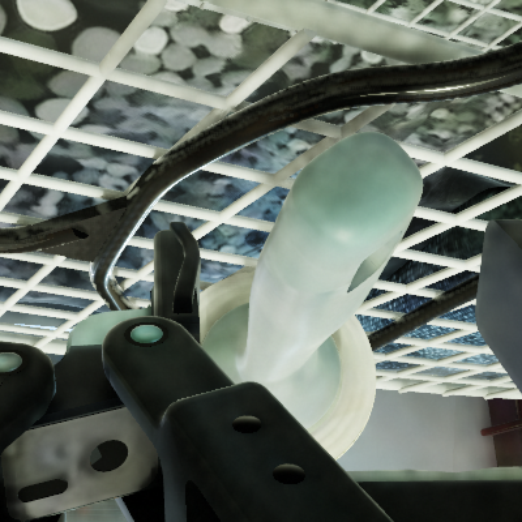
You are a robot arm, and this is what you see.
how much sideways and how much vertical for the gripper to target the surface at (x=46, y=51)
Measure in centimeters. 5.2 centimetres to the left and 3.6 centimetres up.
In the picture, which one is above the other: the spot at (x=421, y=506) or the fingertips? The fingertips.
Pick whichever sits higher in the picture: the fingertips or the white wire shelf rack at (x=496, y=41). The white wire shelf rack at (x=496, y=41).
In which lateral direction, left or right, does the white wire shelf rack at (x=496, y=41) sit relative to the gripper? Right.
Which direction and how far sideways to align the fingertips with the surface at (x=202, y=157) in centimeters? 2.3 centimetres to the left.
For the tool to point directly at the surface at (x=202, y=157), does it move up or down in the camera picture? Up.
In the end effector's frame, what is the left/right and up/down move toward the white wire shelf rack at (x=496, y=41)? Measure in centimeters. 15.3 centimetres to the right and 2.7 centimetres down.
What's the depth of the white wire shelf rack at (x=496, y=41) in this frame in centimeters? About 50.2 centimetres.
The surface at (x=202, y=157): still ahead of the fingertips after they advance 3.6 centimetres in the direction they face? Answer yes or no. No.
